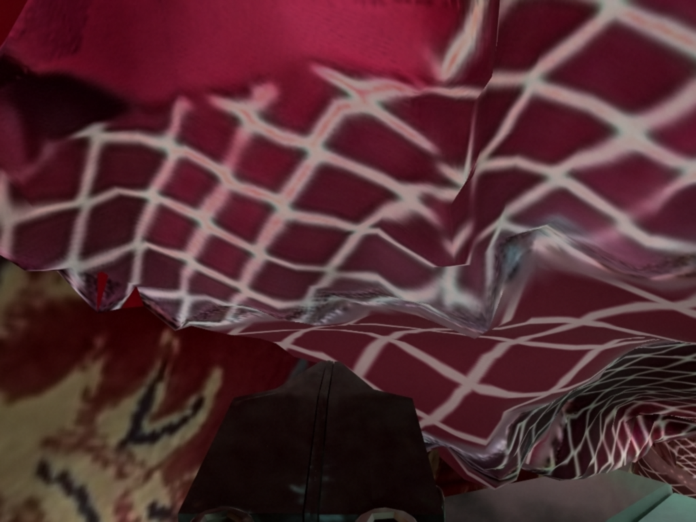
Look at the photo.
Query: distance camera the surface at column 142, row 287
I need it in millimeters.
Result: About 136 mm from the camera.
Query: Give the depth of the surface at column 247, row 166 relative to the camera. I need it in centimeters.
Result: It's about 10.3 cm away.
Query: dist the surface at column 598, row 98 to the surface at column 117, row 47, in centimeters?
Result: Estimated: 7.5 cm.
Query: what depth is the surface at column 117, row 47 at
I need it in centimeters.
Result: Around 9.5 cm.
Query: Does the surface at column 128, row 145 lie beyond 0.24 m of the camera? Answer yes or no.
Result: no
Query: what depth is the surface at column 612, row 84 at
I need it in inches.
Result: Somewhere near 3.2 in.
